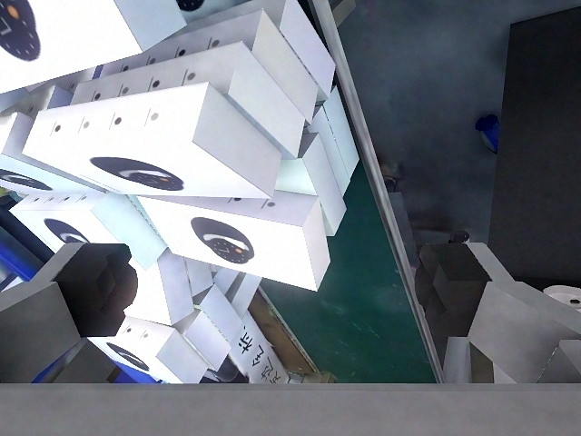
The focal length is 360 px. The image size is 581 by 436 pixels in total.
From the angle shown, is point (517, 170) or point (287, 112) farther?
point (517, 170)

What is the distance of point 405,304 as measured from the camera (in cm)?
50.6

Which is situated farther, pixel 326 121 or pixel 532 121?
pixel 532 121

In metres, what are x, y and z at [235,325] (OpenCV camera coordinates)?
(-0.071, 0.138, 0.468)

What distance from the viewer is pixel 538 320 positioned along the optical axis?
0.233ft

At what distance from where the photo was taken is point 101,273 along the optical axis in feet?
0.269

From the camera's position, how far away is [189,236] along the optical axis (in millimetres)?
335

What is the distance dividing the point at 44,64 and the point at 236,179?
116 mm

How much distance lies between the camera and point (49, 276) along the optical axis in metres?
0.080

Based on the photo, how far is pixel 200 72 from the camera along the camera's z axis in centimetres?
21.0

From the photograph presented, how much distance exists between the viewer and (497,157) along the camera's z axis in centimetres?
56.4

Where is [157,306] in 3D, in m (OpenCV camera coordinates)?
(-0.141, 0.094, 0.386)

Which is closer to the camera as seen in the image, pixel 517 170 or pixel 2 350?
pixel 2 350

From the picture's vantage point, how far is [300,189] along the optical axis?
28.0cm

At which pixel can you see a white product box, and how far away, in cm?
[124, 151], 20.8 cm

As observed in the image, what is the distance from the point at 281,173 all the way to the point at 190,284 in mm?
196

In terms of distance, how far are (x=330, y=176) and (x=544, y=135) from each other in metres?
0.454

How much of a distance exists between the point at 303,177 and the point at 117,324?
7.69 inches
